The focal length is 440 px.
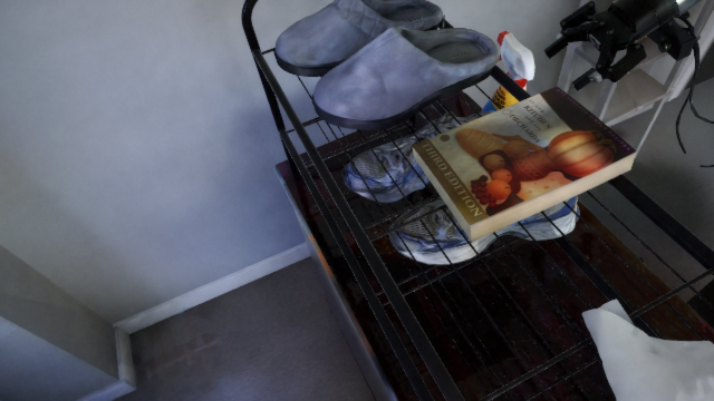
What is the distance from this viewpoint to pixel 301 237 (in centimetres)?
166.8

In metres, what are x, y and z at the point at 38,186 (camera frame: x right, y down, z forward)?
(-0.766, -0.034, 1.064)

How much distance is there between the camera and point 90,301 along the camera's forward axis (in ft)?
4.700

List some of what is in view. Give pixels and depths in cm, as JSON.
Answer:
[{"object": "thick book", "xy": [486, 158], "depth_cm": 49.1}, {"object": "black shoe rack", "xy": [260, 62], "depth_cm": 67.6}, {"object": "grey slipper", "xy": [397, 66], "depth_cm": 53.9}]

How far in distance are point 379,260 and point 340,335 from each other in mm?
1164

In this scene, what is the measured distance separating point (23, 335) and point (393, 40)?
1.168 metres

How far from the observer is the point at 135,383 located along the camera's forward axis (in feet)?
4.954

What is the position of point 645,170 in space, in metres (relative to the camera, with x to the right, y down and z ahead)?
(1.204, -0.123, 1.848)

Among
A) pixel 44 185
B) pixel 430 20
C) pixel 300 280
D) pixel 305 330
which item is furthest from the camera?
pixel 300 280

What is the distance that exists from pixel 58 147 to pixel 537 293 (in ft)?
3.482

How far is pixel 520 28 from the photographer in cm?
135.8

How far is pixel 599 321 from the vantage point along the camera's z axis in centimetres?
37.0

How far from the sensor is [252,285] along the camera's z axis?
1.695 meters

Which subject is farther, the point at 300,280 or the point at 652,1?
the point at 300,280

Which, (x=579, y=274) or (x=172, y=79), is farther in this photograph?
(x=172, y=79)

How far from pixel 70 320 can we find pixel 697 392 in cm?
148.8

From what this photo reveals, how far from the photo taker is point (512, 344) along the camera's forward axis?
2.297 feet

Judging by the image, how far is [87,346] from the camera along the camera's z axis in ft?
4.388
